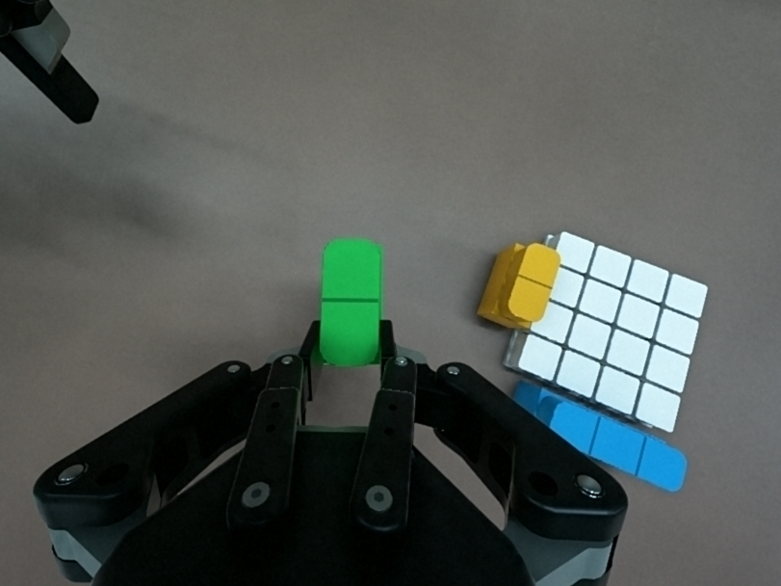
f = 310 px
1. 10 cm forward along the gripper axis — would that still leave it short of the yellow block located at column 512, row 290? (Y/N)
N
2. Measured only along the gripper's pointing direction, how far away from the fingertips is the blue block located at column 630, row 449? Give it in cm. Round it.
Around 3 cm forward.
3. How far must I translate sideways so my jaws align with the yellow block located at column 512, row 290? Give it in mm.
Something like 115 mm to the right.
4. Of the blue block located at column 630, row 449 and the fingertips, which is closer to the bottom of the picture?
The blue block located at column 630, row 449 is closer to the bottom edge than the fingertips.
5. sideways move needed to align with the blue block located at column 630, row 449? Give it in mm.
Looks like 186 mm to the right.
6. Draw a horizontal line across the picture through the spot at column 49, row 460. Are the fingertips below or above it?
In the picture, the fingertips are above the spot at column 49, row 460.
